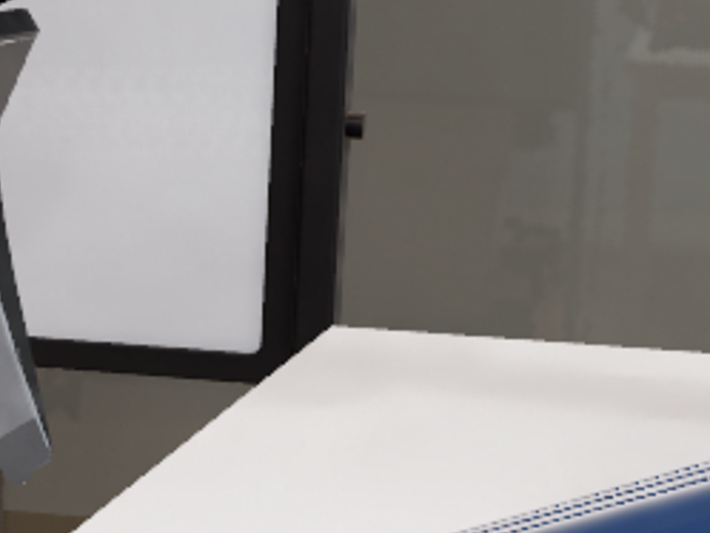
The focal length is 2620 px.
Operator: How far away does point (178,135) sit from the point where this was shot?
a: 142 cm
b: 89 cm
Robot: a
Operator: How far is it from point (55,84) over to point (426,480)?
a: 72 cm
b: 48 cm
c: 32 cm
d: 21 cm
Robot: a
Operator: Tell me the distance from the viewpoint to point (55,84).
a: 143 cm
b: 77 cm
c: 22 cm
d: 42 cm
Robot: a
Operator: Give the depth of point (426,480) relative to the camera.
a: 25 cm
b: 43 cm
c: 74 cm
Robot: c
